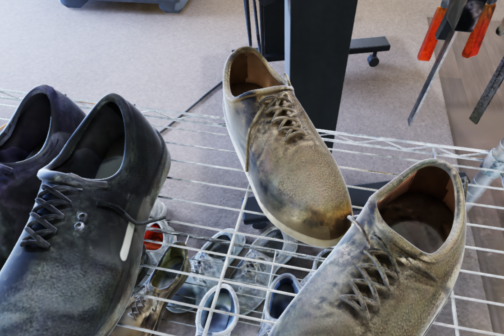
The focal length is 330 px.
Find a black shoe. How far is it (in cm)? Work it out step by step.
Location: (72, 259)
Opposite edges: (30, 216), (139, 265)
Span in pixels = sqrt((139 - 30)**2 + (265 - 216)**2) = 120 px
True span ~ 10.9 cm
Depth = focal length * true span / span in pixels = 330 * 10.9 / 120 = 30.0 cm
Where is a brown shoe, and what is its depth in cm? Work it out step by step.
Location: (396, 301)
Opposite edges: (333, 248), (436, 318)
Span in pixels = sqrt((436 - 333)**2 + (318 - 248)**2) = 125 px
True span ~ 10.3 cm
Depth = focal length * true span / span in pixels = 330 * 10.3 / 125 = 27.2 cm
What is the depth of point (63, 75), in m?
1.567
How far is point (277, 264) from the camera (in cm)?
35.7
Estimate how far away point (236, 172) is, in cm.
118.0
